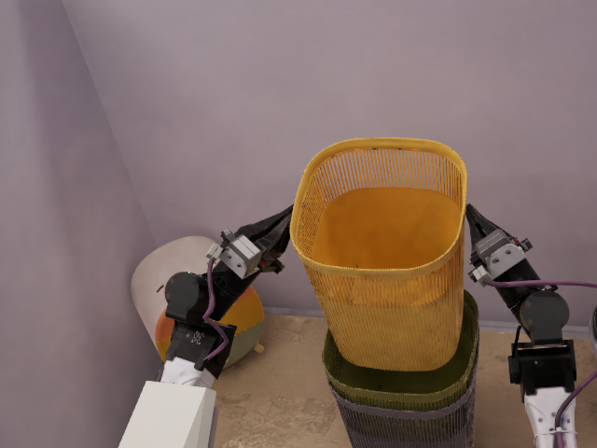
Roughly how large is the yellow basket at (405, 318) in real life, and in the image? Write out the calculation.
True size ~ 36.5 cm
Edges: (373, 368), (381, 137)
Size in the image = sqrt((381 - 373)**2 + (368 - 137)**2) = 231 px
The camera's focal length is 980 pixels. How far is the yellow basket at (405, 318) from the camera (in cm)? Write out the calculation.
Depth = focal length * true size / size in the image = 980 * 36.5 / 231 = 154.8 cm
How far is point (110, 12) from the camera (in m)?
1.726
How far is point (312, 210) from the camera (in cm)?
148.3
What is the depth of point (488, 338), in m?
2.011
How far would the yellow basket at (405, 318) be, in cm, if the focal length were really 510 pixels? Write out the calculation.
Depth = focal length * true size / size in the image = 510 * 36.5 / 231 = 80.6 cm
